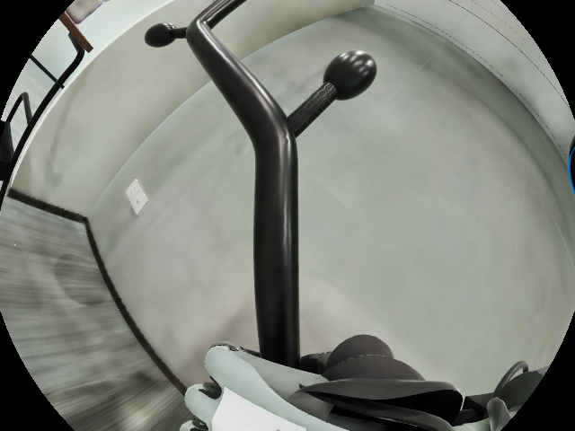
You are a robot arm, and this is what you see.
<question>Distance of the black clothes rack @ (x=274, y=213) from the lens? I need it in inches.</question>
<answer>3.6 in</answer>
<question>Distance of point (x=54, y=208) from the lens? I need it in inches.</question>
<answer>22.6 in</answer>
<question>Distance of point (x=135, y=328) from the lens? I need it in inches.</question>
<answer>24.9 in</answer>
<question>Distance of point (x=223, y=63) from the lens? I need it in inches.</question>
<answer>3.9 in</answer>
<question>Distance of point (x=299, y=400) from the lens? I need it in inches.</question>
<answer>1.6 in</answer>
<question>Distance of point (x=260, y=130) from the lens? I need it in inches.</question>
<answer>3.8 in</answer>
